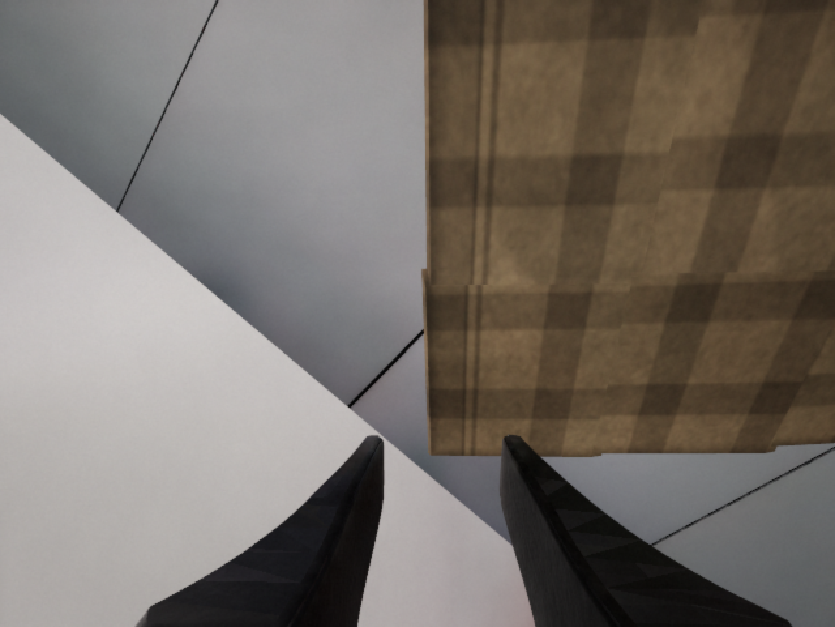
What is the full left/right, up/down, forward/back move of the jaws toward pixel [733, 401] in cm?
10.9 centimetres to the right, 1.2 centimetres up, 2.4 centimetres forward
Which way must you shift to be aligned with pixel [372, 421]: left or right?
left
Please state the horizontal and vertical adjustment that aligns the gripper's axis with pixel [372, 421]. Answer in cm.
9.1 centimetres to the left, 21.6 centimetres down
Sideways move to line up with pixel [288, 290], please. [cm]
19.8 centimetres to the left
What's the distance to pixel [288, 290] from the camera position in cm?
about 47.4 centimetres
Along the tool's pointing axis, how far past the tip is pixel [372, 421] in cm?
about 37.1 centimetres
